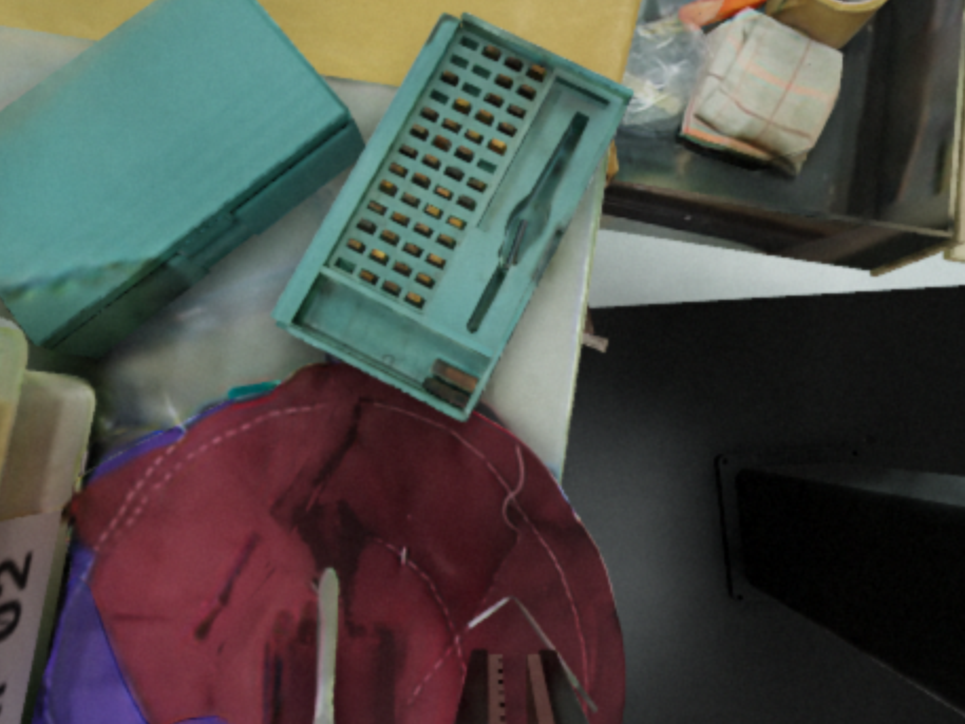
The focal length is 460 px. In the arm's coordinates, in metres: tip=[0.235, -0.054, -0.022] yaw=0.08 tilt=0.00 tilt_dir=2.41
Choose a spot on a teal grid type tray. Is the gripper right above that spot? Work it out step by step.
Teal grid type tray: at (486, 296)
Going straight down, the gripper lands at: (507, 630)
Offset right in the image ≈ -0.007 m
Offset up in the image ≈ 0.106 m
Image right, in the arm's axes = (cos(yaw), sin(yaw)) = (cos(0.08), sin(0.08)) = (0.997, 0.080)
Image up, in the arm's axes = (-sin(yaw), cos(yaw)) = (-0.080, 0.997)
Move = offset right · image right + offset up · image up = -0.007 · (0.997, 0.080) + 0.106 · (-0.080, 0.997) = (-0.015, 0.105) m
Goal = tip + move = (0.235, -0.054) + (-0.015, 0.105) = (0.220, 0.051) m
Distance to move = √((-0.015)² + 0.105²) = 0.106 m
Lined up (within 0.02 m)? 0.106 ≥ 0.02, so no
